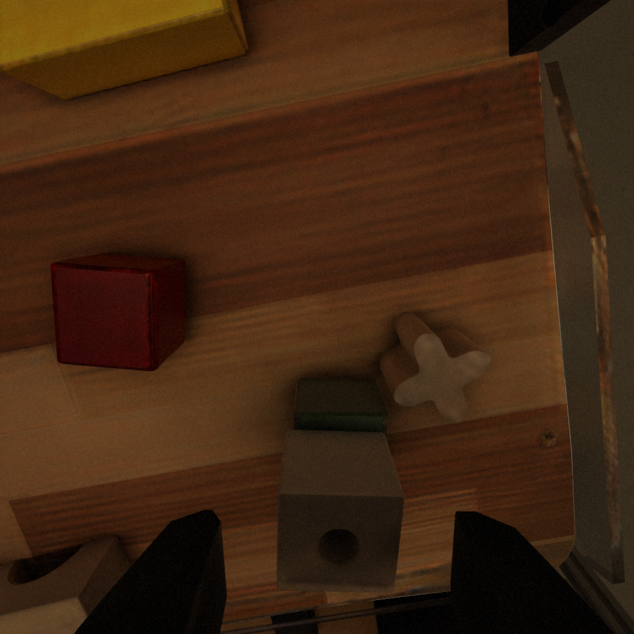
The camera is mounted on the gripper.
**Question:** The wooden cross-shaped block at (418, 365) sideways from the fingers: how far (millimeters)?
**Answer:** Just about 25 millimeters to the right.

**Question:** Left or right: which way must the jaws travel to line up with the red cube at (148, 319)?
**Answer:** For the red cube at (148, 319), it's left.

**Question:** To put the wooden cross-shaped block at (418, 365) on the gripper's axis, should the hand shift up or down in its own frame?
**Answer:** You'd move up.

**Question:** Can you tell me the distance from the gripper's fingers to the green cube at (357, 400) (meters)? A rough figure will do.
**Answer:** The gap is 0.05 meters.

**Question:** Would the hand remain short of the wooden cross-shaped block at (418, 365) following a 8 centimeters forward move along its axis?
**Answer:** Nope.

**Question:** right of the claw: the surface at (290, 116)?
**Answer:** Nope.

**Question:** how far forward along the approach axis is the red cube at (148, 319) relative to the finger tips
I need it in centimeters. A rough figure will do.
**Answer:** 4 centimeters.

